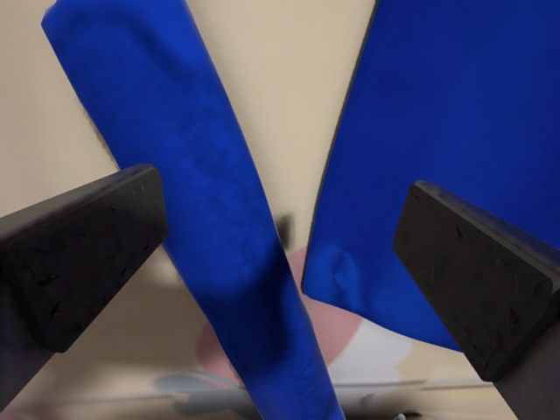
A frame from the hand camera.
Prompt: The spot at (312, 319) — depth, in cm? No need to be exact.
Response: 18 centimeters

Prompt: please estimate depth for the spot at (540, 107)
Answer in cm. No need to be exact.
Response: 11 centimeters

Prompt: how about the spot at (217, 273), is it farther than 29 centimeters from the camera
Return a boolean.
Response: False

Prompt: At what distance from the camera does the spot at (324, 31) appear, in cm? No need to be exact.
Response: 11 centimeters

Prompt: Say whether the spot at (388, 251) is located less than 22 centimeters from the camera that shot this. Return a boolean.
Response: True

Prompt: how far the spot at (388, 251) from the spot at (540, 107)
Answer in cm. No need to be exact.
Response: 10 centimeters

